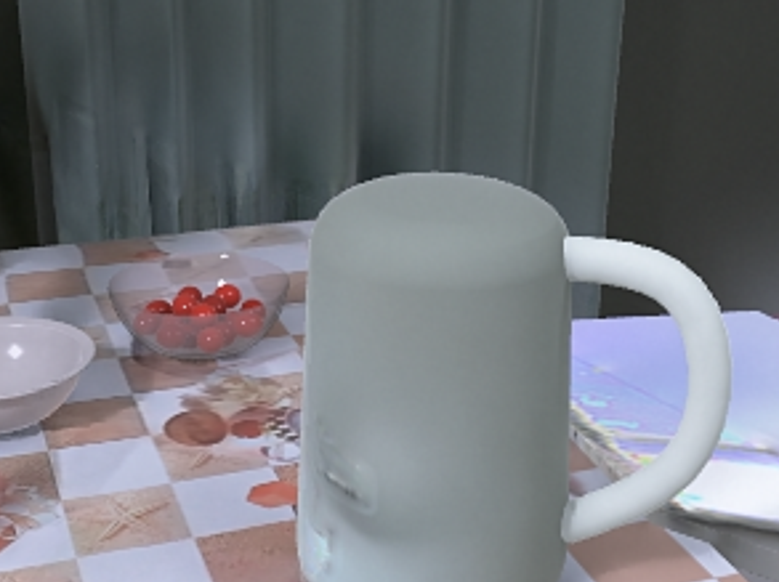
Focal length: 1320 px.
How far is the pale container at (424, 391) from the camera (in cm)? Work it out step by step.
Physical size ≈ 21.1 cm
Edge pixels: (303, 397), (725, 416)
Size in the image = sqrt((725 - 303)^2 + (416 - 397)^2) = 422 px
Depth = focal length * physical size / size in the image = 1320 * 21.1 / 422 = 66.0 cm
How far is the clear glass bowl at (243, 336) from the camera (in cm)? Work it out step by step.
Physical size ≈ 11.8 cm
Edge pixels: (114, 306), (281, 306)
Size in the image = 281 - 114 = 167 px
Depth = focal length * physical size / size in the image = 1320 * 11.8 / 167 = 93.3 cm
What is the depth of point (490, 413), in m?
0.635
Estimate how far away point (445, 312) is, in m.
0.611
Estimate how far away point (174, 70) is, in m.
1.496
